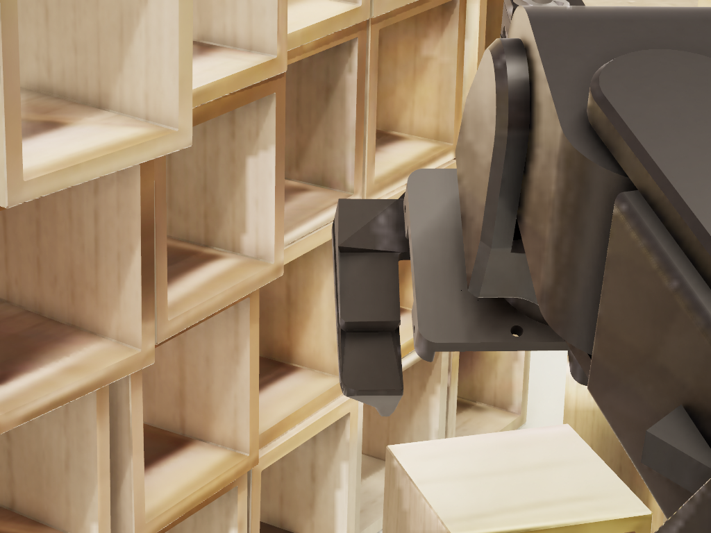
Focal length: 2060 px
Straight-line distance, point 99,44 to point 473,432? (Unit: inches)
16.9 inches.
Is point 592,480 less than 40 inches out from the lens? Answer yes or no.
Yes.
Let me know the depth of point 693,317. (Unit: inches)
18.2 inches.
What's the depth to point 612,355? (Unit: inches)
20.2 inches.
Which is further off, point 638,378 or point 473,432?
Point 473,432.
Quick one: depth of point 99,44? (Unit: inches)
28.3 inches.
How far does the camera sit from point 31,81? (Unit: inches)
29.4 inches.
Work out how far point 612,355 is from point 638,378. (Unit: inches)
0.6 inches.
